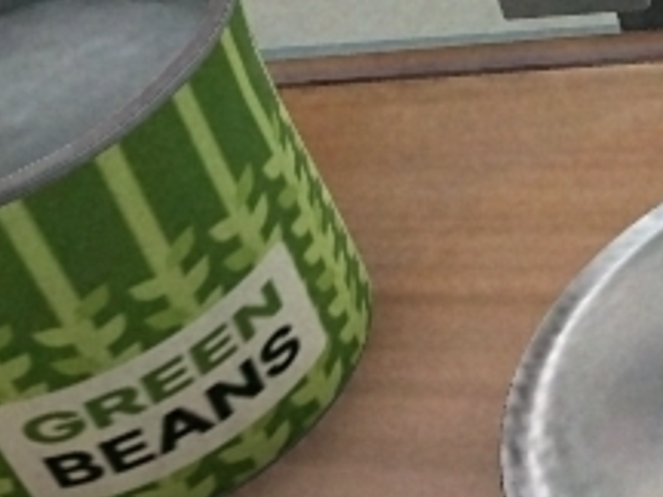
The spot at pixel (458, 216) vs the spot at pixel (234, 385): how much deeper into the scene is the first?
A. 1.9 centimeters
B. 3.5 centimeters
B
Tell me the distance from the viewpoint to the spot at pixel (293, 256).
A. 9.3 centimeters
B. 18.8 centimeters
B
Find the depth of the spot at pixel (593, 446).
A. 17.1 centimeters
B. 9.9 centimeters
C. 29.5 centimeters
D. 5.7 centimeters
A
